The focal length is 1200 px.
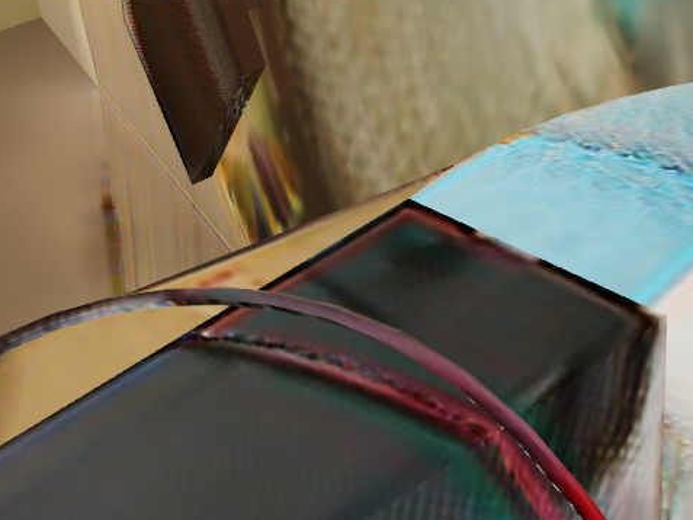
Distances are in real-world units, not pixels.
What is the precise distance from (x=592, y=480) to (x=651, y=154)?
0.420 feet

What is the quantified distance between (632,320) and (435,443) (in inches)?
1.20

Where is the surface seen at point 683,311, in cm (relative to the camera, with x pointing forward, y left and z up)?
(21.2, -5.8, -0.9)

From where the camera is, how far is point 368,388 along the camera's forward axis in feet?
0.500

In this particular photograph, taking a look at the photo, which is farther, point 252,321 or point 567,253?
point 567,253

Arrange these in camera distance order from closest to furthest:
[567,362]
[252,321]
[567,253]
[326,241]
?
[567,362], [252,321], [567,253], [326,241]

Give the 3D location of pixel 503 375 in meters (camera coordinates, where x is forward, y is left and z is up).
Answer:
(0.149, -0.019, -0.014)

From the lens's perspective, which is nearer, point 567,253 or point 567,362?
point 567,362

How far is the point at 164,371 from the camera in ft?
0.539

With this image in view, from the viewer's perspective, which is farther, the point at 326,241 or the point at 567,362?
the point at 326,241

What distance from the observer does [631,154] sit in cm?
26.9

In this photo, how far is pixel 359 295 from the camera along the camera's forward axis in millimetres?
168

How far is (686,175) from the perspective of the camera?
0.842 ft

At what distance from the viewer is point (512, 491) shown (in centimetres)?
14.7

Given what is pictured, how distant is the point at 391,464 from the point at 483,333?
2.4cm

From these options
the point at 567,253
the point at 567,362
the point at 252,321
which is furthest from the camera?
the point at 567,253

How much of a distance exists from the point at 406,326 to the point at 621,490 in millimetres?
35

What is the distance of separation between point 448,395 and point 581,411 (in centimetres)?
1.6

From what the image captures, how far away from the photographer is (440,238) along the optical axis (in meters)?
0.175

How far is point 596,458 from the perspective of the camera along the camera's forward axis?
0.506 feet

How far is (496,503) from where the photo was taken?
0.146 metres

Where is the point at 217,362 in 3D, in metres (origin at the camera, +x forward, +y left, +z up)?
(0.163, 0.018, -0.014)

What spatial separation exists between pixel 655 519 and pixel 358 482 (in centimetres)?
5.0
